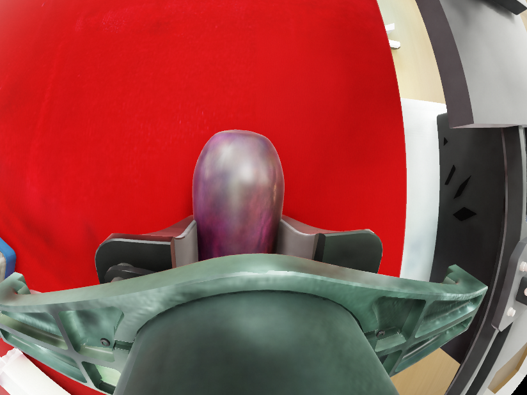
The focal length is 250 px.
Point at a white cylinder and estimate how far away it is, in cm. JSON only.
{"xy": [20, 359], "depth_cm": 13.1}
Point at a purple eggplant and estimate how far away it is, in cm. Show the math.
Pixel: (246, 167)
Opposite edges: (192, 197), (284, 188)
Apparent span = √((284 - 192)² + (197 - 188)²) = 92 px
Physical span ≈ 4.1 cm
Distance = focal length × physical span / apparent span = 250 × 4.1 / 92 = 11.1 cm
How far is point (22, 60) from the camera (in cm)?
15.6
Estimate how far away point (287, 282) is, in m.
0.041
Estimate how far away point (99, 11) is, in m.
0.158
